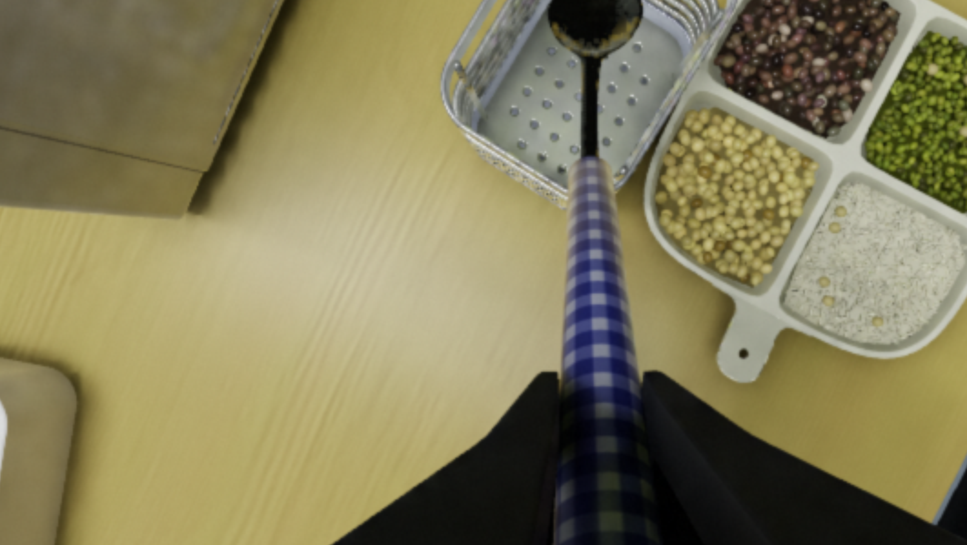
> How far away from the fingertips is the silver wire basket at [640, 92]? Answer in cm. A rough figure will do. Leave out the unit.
25
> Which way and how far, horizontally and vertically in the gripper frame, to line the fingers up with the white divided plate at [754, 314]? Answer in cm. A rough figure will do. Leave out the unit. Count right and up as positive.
+9, -9
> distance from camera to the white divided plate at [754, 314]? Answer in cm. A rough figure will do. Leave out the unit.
33
